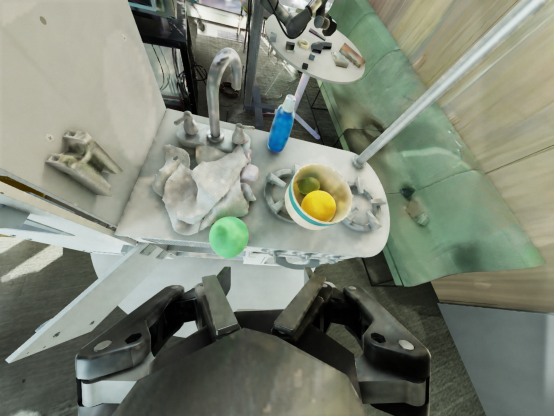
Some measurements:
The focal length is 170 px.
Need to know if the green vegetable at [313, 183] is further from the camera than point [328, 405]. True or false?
true
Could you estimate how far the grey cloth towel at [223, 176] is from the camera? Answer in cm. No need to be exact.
32 cm
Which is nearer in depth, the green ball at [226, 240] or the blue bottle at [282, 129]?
the green ball
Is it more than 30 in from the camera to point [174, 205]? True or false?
false
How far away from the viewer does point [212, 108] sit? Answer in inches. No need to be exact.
13 in
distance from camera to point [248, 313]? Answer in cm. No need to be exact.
10 cm
